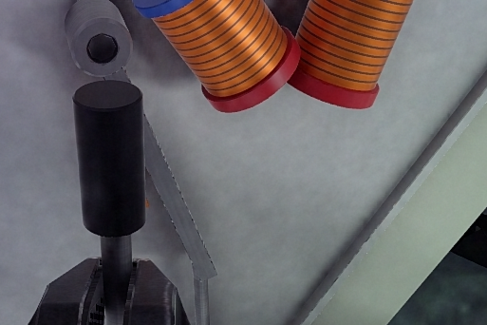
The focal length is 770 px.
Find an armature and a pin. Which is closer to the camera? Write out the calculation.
Armature: at (156, 162), depth ≈ 21.8 cm
Pin: at (99, 167), depth ≈ 13.1 cm
Depths: 13.1 < 21.8
Closer to the camera: pin
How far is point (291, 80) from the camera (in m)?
0.210
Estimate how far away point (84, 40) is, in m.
0.193
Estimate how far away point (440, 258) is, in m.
0.296
